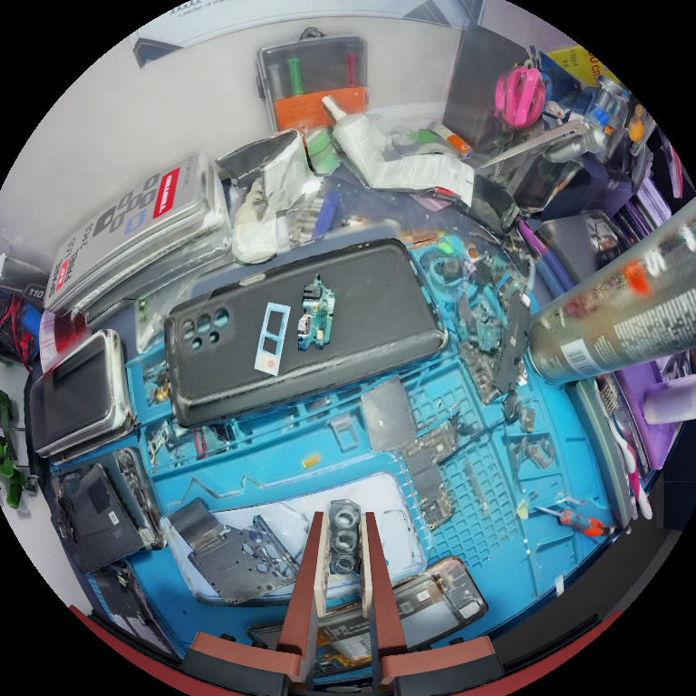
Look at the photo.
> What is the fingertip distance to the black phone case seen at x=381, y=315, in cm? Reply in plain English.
11.6 centimetres, roughly.
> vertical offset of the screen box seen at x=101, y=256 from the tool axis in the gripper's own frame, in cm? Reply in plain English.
Go 14.5 centimetres up.
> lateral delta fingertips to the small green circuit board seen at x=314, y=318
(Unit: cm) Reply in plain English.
Just about 1.8 centimetres to the left.
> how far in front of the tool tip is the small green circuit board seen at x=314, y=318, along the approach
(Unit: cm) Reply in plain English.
Estimated 6.3 centimetres.
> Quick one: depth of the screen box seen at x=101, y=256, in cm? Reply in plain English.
Its depth is about 12.7 centimetres.
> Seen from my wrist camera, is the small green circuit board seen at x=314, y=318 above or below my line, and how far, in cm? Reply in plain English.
Shift 9.2 centimetres up to line up.
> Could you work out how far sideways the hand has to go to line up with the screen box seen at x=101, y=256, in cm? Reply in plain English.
Roughly 18.3 centimetres to the left.
